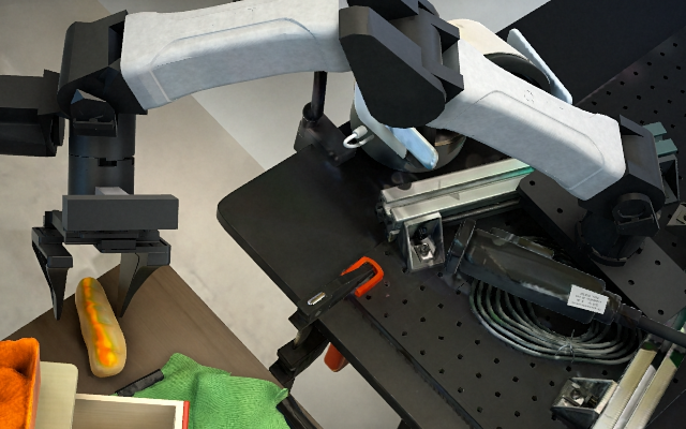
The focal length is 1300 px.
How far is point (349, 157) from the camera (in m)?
1.356
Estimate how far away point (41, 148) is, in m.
1.103
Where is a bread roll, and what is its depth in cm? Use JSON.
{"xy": [100, 327], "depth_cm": 117.7}
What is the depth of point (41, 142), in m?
1.096
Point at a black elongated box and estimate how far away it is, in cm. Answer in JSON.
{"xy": [530, 269], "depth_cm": 123.0}
